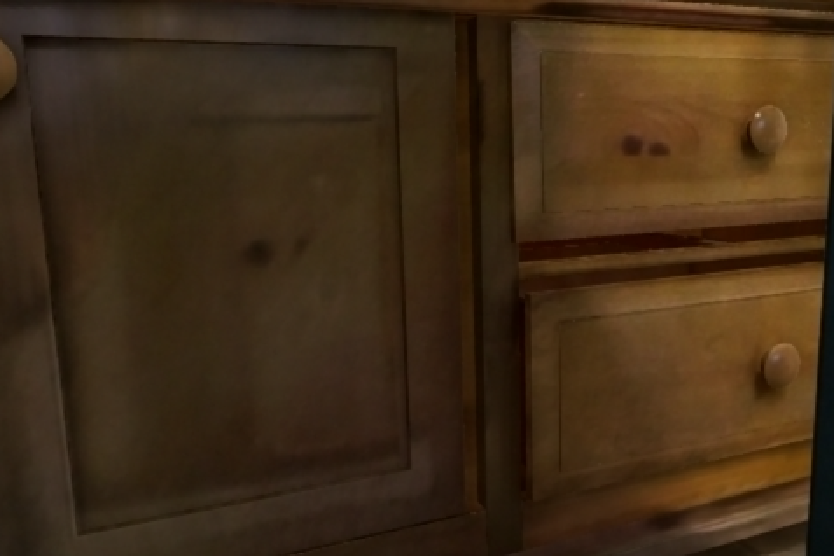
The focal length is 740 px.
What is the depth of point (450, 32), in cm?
60.9
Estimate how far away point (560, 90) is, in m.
0.640
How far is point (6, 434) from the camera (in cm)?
52.0
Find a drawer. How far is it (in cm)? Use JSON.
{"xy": [696, 93], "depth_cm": 69.7}
